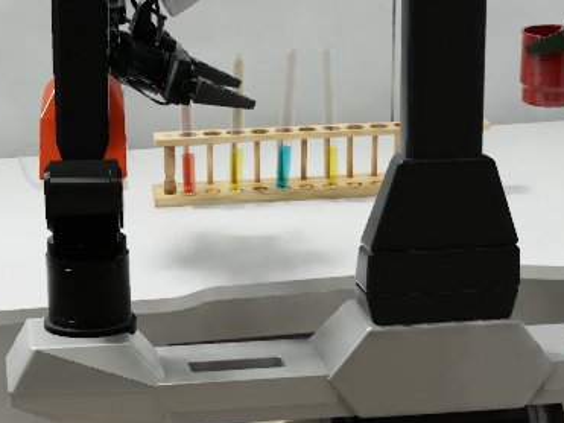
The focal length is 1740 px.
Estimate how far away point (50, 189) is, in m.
1.599
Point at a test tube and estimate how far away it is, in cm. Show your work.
Location: (294, 67)
Endpoints: (286, 132), (292, 47)
Size in the image = √((292 − 286)² + (132 − 47)²) = 85 px
True size ≈ 10.1 cm
Depth = focal length × true size ÷ size in the image = 1740 × 10.1 ÷ 85 = 206.8 cm
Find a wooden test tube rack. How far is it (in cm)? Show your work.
Location: (358, 184)
Endpoints: (274, 128), (277, 202)
Size in the image = √((277 − 274)² + (202 − 128)²) = 74 px
True size ≈ 9.0 cm
Depth = focal length × true size ÷ size in the image = 1740 × 9.0 ÷ 74 = 211.6 cm
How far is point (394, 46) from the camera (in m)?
2.378
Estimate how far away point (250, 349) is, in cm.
170.7
